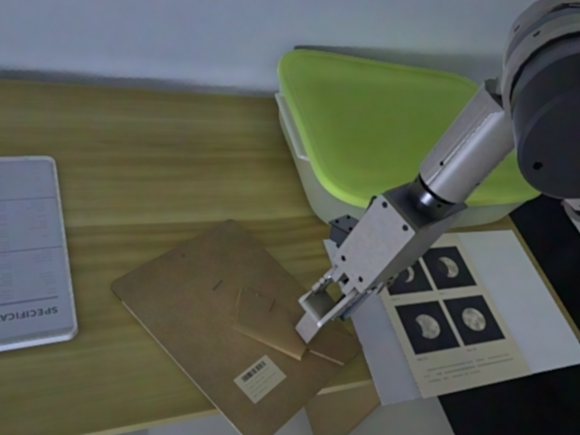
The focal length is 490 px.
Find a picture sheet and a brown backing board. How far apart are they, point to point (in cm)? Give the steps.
Picture sheet: at (438, 324), depth ~ 56.3 cm
Brown backing board: at (256, 314), depth ~ 49.6 cm
Gap across the image ~ 20.1 cm
Depth gap = 56.3 - 49.6 = 6.7 cm
Straight-line distance = sqrt(gap across the image**2 + depth gap**2) = sqrt(20.1**2 + 6.7**2) = 21.2 cm
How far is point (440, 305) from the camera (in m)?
0.580
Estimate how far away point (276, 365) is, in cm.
47.5
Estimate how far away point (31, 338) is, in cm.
41.1
